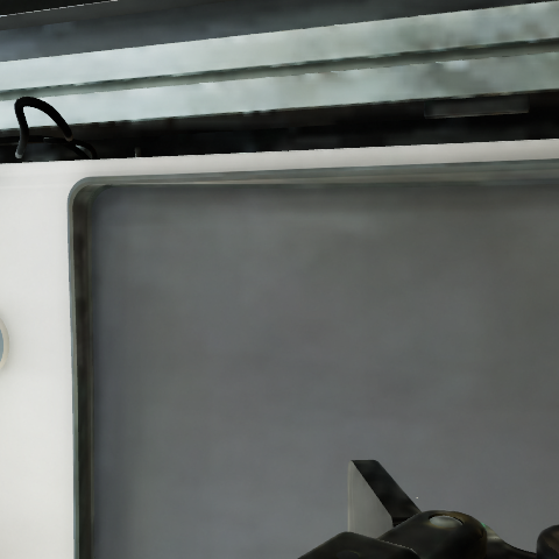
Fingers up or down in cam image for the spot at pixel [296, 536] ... down
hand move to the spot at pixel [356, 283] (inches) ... right by 4, then up by 1, then forward by 12
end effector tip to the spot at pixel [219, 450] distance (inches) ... 14
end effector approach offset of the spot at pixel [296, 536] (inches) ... 12
